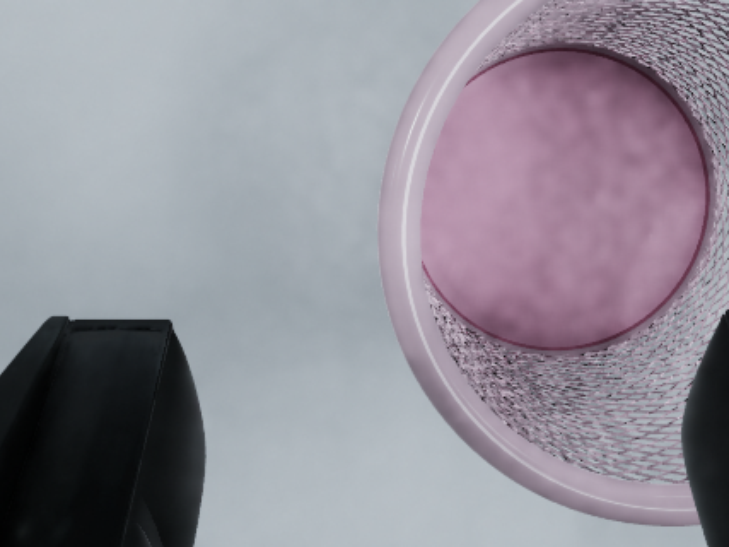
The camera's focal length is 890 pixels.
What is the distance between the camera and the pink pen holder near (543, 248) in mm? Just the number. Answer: 219
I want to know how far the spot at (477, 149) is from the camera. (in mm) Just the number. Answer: 216
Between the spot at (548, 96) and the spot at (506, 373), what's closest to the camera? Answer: spot at (506, 373)
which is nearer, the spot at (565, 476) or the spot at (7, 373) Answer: spot at (7, 373)
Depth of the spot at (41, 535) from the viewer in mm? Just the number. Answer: 67
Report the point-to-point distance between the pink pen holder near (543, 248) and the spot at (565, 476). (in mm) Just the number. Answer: 98
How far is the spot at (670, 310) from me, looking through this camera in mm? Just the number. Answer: 216
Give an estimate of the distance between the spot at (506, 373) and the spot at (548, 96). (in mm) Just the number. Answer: 71
